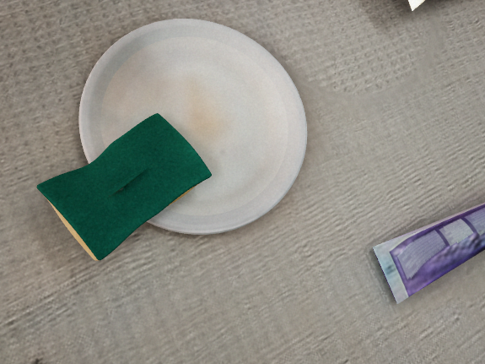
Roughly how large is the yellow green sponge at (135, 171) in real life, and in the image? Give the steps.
Physical size ~ 9.8 cm
Opposite edges: (65, 225), (182, 136)
Size in the image = sqrt((182 - 65)**2 + (225 - 136)**2) = 147 px
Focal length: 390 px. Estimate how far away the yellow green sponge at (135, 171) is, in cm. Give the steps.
Depth = focal length * physical size / size in the image = 390 * 9.8 / 147 = 26.0 cm
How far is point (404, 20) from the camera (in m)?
0.378
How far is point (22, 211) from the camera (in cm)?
27.7
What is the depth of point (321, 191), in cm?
32.8
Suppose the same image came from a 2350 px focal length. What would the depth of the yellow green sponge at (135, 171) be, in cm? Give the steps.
Depth = focal length * physical size / size in the image = 2350 * 9.8 / 147 = 156.7 cm
